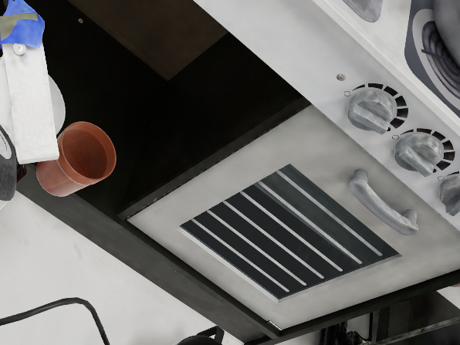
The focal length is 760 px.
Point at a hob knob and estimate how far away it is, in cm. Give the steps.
Pixel: (367, 105)
Endpoints: (348, 103), (392, 118)
Size in the image = sqrt((392 - 348)^2 + (118 - 103)^2) = 46 px
Physical size ≈ 4.3 cm
Depth = focal length * physical size / size in the image = 760 * 4.3 / 46 = 71.0 cm
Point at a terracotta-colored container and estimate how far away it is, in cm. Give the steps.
Pixel: (59, 176)
Endpoints: (47, 192), (105, 133)
Size in the image = sqrt((105 - 47)^2 + (192 - 133)^2) = 83 px
Physical size ≈ 10.2 cm
Depth = focal length * physical size / size in the image = 760 * 10.2 / 83 = 93.4 cm
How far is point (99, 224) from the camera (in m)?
1.007
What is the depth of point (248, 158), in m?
0.836
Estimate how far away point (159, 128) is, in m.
1.045
